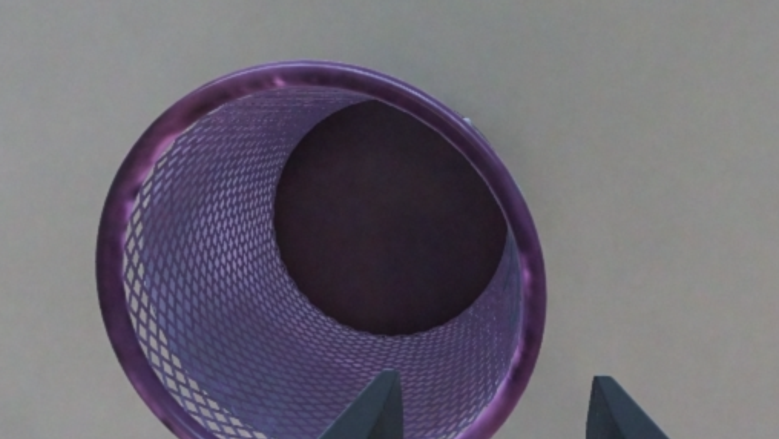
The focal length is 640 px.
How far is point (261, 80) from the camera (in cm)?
11.4
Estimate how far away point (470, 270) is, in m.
0.218
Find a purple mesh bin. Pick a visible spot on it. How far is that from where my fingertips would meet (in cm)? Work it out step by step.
Where the fingertips would meet: at (495, 399), depth ≈ 11.1 cm
Purple mesh bin: at (249, 261), depth ≈ 19.5 cm
Forward = object depth - fingertip depth = 19.5 - 11.1 = 8.4 cm
Right of the fingertips ≈ -7.1 cm
Down from the fingertips ≈ -2.7 cm
Total distance = sqrt(forward^2 + right^2 + down^2) = sqrt(8.4^2 + (-7.1)^2 + (-2.7)^2) = 11.3 cm
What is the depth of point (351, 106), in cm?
20.4
